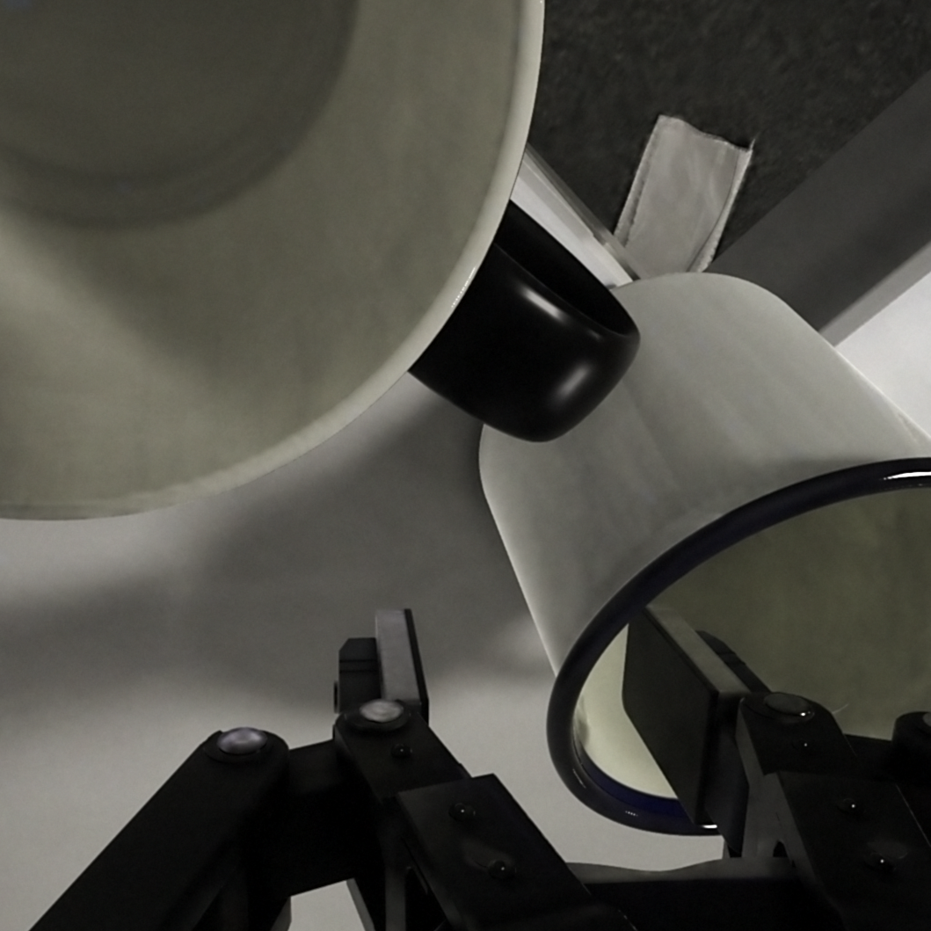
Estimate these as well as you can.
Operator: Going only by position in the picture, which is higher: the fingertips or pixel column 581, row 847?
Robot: The fingertips
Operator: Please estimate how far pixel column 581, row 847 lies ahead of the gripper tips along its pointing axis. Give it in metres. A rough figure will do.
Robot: 0.13 m
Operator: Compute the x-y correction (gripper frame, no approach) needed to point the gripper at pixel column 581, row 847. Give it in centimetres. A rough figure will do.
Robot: Right by 6 cm and down by 14 cm
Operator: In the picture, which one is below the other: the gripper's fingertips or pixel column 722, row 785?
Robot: Pixel column 722, row 785
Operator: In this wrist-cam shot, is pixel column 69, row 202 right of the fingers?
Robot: No
